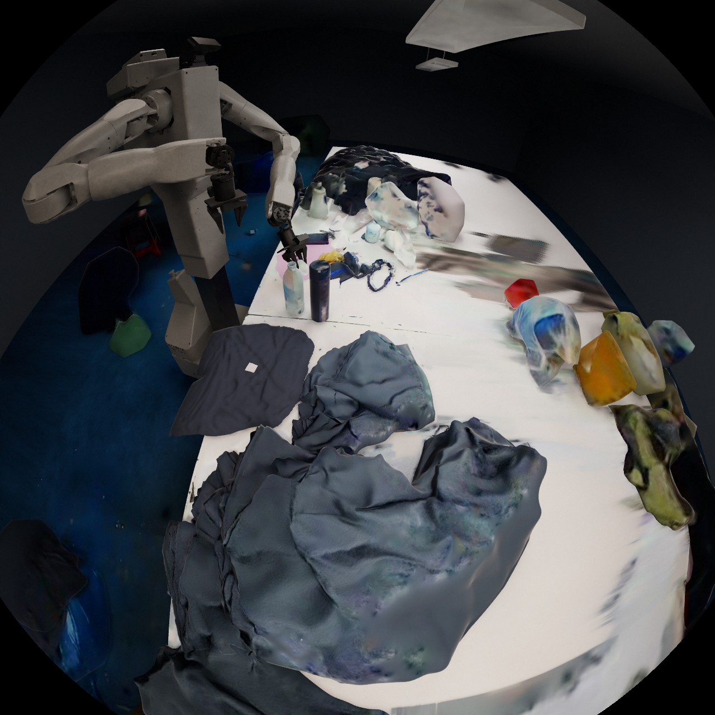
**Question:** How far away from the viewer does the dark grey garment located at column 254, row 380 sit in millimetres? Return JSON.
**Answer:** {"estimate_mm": 832}

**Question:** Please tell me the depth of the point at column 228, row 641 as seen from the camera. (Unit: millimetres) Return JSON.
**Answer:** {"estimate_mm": 363}

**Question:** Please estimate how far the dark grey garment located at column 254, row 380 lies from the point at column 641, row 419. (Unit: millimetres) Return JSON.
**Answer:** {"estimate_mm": 1469}

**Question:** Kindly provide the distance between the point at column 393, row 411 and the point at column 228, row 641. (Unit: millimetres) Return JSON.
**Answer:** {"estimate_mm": 683}

